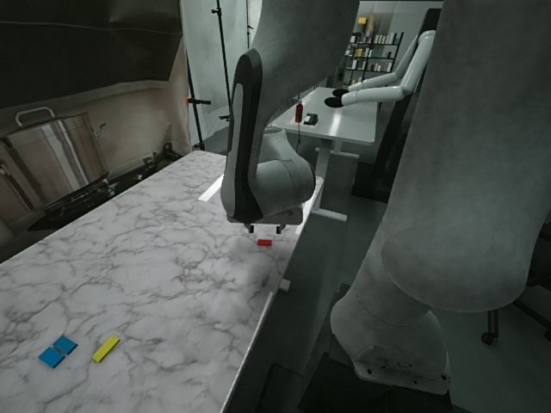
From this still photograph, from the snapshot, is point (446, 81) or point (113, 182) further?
point (113, 182)

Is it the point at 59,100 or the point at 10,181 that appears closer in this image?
the point at 10,181

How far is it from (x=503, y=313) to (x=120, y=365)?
187.1 centimetres

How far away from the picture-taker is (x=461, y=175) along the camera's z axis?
6.38 inches

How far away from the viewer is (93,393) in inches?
14.68

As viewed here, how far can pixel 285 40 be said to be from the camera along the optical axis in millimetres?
227

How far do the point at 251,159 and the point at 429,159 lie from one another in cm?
20.5

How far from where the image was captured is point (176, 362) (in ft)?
1.349

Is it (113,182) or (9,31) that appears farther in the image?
(113,182)

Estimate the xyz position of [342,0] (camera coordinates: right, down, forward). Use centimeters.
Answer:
(6.5, -20.2, 21.0)

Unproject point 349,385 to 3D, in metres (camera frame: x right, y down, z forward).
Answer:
(0.170, 0.413, 0.495)

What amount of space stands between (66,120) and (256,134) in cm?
72.9

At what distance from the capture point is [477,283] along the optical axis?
0.150m

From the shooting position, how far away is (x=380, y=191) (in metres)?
2.009

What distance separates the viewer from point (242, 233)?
0.681m

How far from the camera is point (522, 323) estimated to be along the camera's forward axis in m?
1.222

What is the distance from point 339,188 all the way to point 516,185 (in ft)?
7.095
